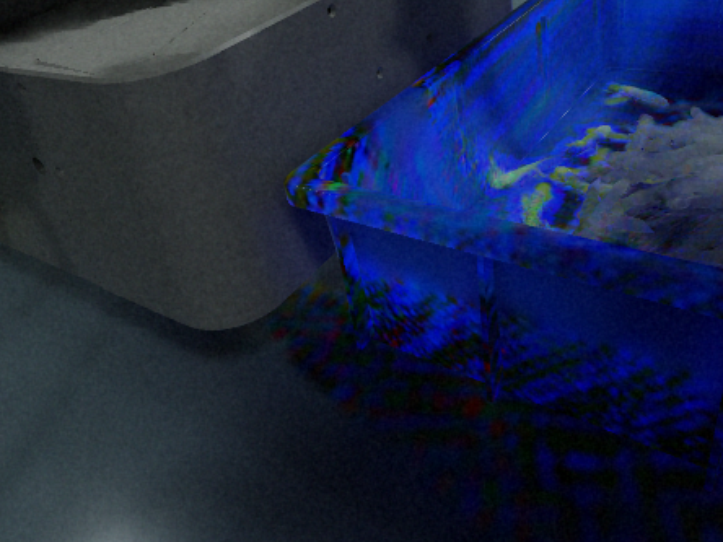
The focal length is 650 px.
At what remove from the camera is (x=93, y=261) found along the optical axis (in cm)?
50.1

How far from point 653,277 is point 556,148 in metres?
0.423

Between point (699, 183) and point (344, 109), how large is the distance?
0.282 meters

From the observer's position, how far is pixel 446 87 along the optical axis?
1.798ft

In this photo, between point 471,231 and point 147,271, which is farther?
point 147,271

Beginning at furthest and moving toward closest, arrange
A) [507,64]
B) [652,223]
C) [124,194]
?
1. [507,64]
2. [652,223]
3. [124,194]

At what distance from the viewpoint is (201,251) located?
1.374 feet

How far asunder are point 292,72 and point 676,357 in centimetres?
28.0

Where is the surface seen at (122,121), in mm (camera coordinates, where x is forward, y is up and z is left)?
(366, 87, 138)

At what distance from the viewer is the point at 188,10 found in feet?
1.492

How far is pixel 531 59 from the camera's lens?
0.668 m

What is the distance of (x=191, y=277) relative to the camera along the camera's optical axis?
1.418 feet

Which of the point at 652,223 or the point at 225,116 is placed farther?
the point at 652,223

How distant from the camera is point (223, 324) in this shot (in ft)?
1.498

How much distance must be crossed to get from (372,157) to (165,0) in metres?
0.212

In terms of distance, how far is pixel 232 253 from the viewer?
0.426 meters

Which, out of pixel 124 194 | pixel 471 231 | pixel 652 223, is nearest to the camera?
pixel 471 231

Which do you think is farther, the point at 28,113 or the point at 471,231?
the point at 28,113

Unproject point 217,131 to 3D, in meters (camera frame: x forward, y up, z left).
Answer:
(0.382, 0.084, 0.086)

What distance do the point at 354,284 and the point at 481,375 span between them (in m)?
0.106

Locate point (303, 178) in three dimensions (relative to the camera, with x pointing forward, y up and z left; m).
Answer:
(0.429, 0.062, 0.039)

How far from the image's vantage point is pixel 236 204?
1.350ft

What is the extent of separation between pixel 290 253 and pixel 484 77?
0.875ft
